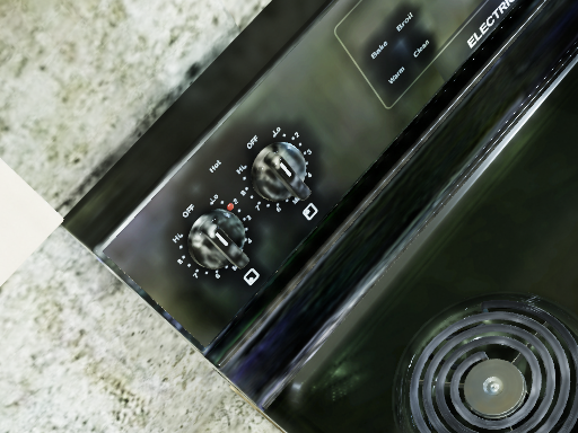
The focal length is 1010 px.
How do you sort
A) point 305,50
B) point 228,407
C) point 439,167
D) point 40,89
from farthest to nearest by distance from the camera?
point 228,407 > point 439,167 > point 305,50 > point 40,89

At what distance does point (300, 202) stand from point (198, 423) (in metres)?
0.32

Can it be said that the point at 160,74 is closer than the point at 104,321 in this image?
Yes

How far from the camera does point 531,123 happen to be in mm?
1004

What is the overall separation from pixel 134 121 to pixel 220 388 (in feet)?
1.14

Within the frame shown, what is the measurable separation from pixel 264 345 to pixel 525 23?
0.39 meters

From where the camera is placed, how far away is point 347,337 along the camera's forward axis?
0.95 m

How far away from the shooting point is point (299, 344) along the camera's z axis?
0.94 m

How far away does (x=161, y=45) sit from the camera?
78.3 cm

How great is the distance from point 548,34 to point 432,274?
26.1cm

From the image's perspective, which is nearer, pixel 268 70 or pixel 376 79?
pixel 268 70

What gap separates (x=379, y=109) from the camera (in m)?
0.84

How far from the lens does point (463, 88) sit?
938 millimetres

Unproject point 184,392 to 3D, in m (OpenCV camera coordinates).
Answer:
(-0.103, 0.174, 0.998)

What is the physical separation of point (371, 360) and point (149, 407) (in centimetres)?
22.0

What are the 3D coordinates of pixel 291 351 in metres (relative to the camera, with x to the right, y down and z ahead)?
(0.003, 0.125, 0.937)

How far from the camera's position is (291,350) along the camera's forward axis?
3.072 ft

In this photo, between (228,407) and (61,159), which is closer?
(61,159)

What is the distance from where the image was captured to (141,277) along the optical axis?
0.76 m

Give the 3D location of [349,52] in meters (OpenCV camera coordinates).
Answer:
(0.048, -0.131, 0.805)

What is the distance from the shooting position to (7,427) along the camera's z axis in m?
0.86

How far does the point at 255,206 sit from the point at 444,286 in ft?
0.77

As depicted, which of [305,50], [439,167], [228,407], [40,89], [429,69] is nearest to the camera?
[40,89]
